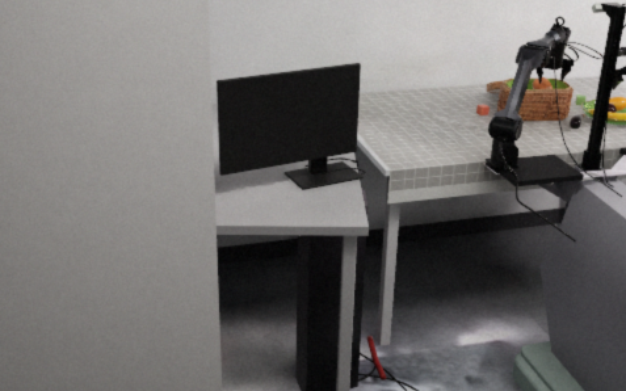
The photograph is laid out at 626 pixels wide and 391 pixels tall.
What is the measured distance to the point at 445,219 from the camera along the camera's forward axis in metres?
3.756

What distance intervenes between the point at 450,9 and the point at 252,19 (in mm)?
851

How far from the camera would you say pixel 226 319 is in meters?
3.116

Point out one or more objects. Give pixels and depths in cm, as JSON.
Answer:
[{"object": "computer screen", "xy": [314, 113], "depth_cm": 242.4}]

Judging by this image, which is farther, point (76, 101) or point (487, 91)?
point (487, 91)

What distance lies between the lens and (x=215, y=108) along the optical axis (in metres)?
3.153

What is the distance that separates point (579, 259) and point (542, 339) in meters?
0.605

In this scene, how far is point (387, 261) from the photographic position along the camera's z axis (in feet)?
9.263

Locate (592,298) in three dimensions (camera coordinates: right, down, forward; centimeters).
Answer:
(87.8, 32.4, 248.3)

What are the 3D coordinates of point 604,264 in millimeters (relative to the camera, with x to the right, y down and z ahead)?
(902, 213, 2446)

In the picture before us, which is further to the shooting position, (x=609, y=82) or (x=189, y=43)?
(x=609, y=82)

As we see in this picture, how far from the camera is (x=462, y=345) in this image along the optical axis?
2994mm

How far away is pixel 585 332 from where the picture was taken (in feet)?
8.323

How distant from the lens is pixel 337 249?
2476 millimetres

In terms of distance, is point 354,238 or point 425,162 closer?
point 354,238

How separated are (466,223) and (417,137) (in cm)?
102.2

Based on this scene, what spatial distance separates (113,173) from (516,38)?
2212 millimetres

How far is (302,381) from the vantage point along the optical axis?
2695 mm
